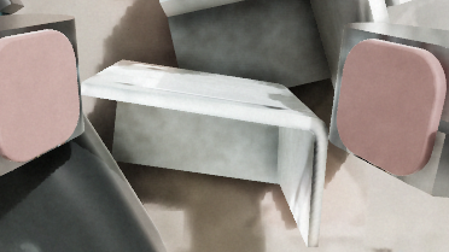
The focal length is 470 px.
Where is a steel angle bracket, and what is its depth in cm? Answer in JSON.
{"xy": [206, 135], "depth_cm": 20.7}
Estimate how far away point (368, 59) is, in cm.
11.7
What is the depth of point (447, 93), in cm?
10.1
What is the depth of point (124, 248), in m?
0.172
